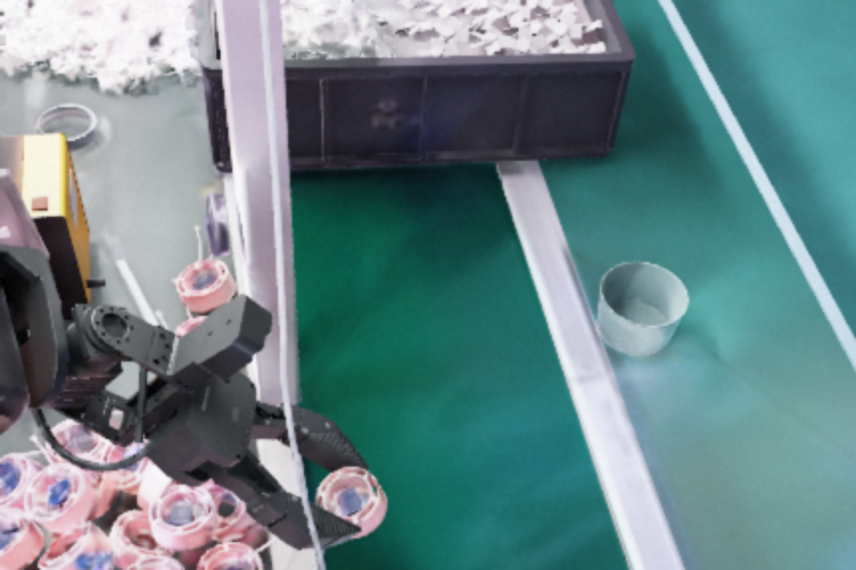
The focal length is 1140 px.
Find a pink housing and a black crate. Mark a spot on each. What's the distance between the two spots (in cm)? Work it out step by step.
Pink housing: pixel (346, 493), depth ≈ 96.1 cm
Black crate: pixel (469, 90), depth ≈ 130.6 cm
Offset across the image ≈ 43.7 cm
Depth offset = 130.6 − 96.1 = 34.5 cm
Total distance = √(offset across the image² + depth offset²) = √(43.7² + 34.5²) = 55.7 cm
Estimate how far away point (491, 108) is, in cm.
133.2
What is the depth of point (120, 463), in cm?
85.4
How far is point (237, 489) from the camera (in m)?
0.875
